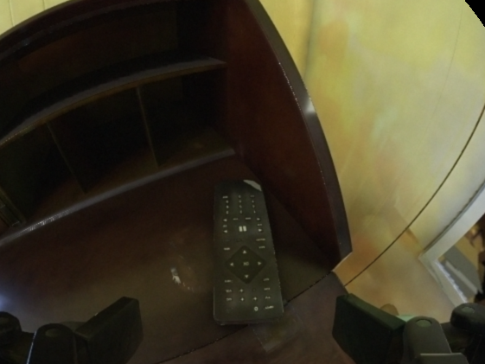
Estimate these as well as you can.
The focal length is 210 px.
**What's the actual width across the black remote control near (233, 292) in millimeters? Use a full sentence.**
A gripper closing on the black remote control near (233, 292) needs an opening of about 55 millimetres.

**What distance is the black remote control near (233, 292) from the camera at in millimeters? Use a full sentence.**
From the viewpoint of this photo, the black remote control near (233, 292) is 157 millimetres away.

